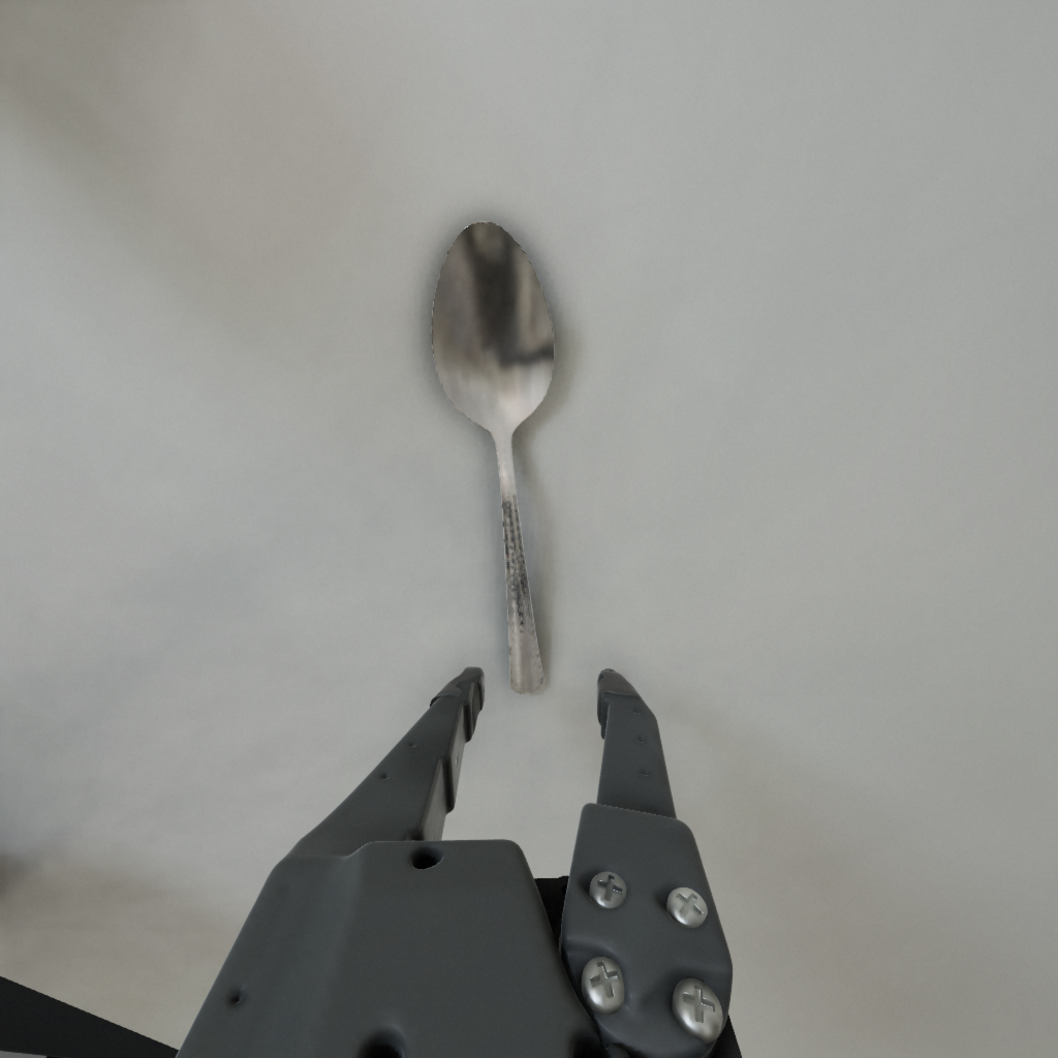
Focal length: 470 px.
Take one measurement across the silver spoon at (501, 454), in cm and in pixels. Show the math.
True size ≈ 14.3 cm
Edges: (482, 221), (522, 694)
Size in the image = sqrt((522 - 482)^2 + (694 - 221)^2) = 475 px
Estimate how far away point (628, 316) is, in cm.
12.9
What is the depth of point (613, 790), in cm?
9.3
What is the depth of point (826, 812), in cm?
20.1
